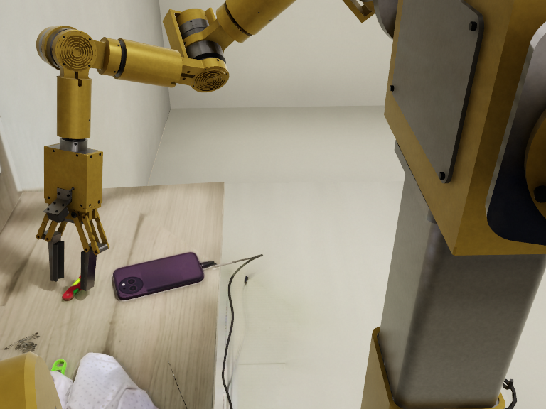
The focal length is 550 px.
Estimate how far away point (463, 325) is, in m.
0.668
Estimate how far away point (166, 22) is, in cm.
103.5
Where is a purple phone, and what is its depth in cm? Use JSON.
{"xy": [188, 265], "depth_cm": 98.6}
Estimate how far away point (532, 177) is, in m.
0.364
